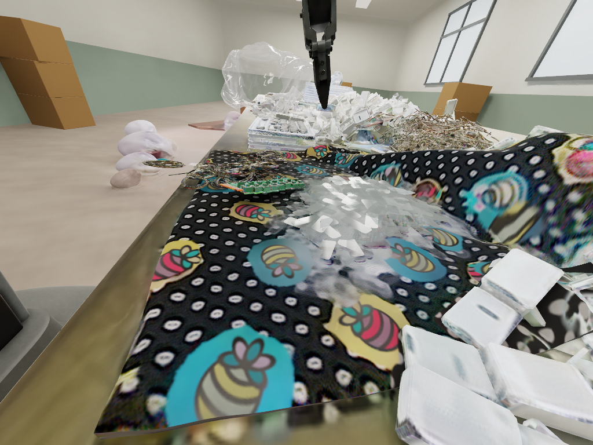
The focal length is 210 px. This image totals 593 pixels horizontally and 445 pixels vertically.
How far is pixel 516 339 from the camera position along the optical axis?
8.6 centimetres

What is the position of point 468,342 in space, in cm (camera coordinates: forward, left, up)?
(8.3, -6.7, -4.7)

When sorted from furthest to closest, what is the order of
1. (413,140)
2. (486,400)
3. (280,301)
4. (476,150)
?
(413,140), (476,150), (280,301), (486,400)

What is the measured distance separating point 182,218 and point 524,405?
167 millimetres

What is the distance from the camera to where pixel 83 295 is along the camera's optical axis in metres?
0.574

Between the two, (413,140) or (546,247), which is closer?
(546,247)

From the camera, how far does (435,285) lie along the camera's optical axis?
0.350ft

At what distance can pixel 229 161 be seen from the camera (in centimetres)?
23.3

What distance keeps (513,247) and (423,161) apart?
0.092 meters

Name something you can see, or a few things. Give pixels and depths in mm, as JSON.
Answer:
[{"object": "green circuit board strip", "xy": [252, 187], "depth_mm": 149}, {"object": "white case", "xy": [529, 283], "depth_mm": 90}, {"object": "clear plastic bag", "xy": [260, 68], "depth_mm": 717}]

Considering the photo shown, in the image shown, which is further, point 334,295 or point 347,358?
point 334,295

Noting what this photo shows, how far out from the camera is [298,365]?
2.78 inches

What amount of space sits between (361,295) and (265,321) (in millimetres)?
46

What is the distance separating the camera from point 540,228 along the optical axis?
0.445 feet

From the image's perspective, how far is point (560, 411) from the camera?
6.1cm

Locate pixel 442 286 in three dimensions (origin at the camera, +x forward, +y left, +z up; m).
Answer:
(0.106, -0.072, -0.032)

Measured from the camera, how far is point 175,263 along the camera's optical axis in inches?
3.94

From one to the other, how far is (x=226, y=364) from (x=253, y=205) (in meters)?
0.107
